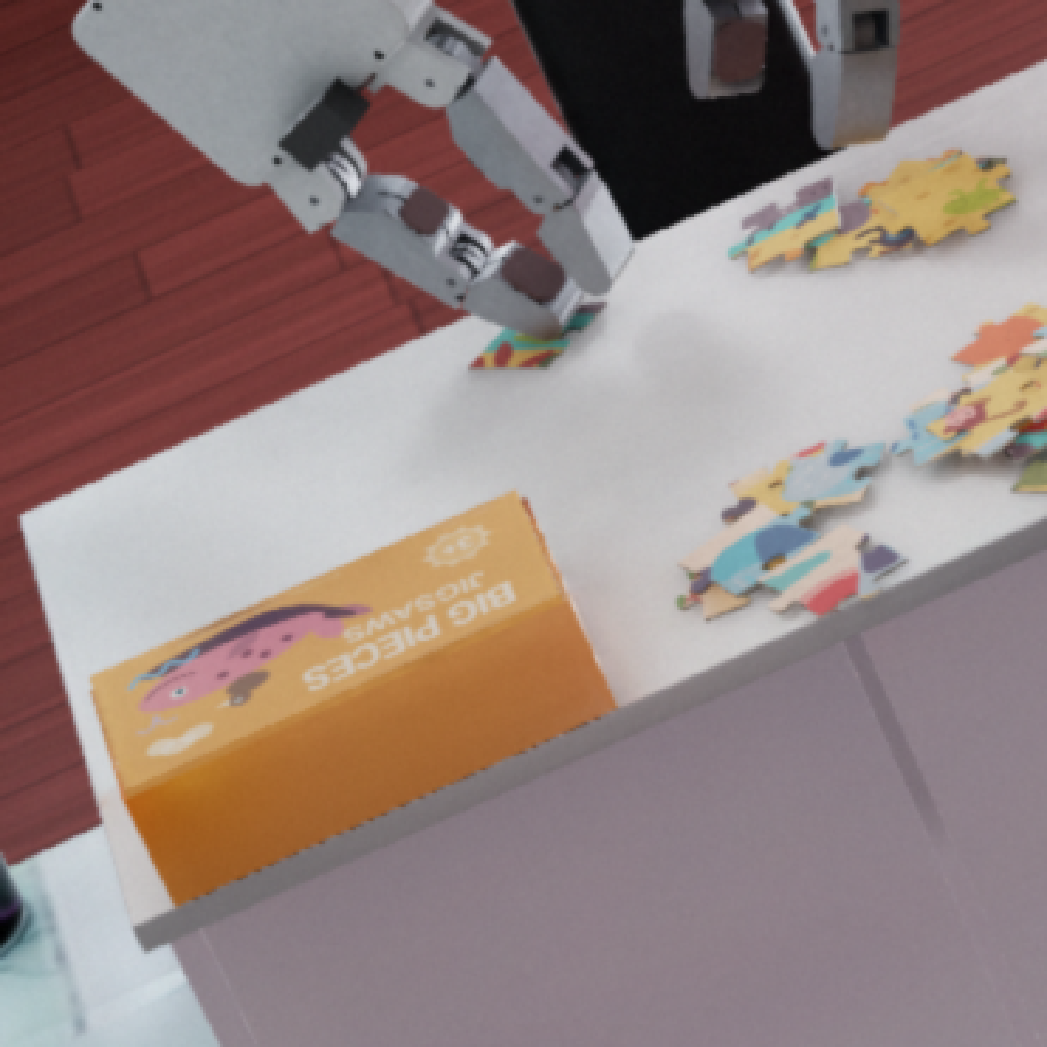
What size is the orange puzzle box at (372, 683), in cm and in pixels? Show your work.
Physical size ≈ 22.7 cm
Opposite edges: (121, 796), (569, 595)
Size in pixels = √((569 − 121)² + (796 − 595)²) = 491 px
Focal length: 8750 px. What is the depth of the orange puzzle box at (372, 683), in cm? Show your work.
Depth = focal length × physical size ÷ size in pixels = 8750 × 22.7 ÷ 491 = 404.5 cm
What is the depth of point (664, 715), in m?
4.090
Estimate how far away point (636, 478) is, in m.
4.273
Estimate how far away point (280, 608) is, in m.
4.137
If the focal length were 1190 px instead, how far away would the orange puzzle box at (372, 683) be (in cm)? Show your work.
Depth = focal length × physical size ÷ size in pixels = 1190 × 22.7 ÷ 491 = 55.0 cm
